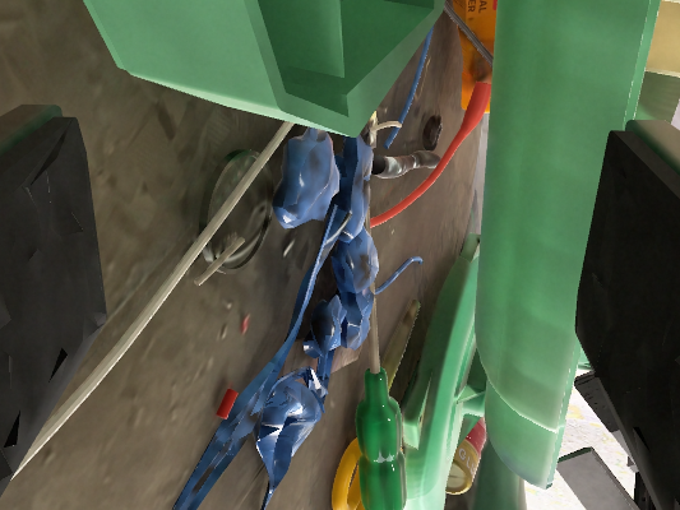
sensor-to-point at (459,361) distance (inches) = 16
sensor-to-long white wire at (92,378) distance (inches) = 6
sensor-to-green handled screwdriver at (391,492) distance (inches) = 14
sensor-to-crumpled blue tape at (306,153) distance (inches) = 9
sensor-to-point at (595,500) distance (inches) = 17
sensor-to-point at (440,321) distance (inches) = 16
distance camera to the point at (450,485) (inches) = 21
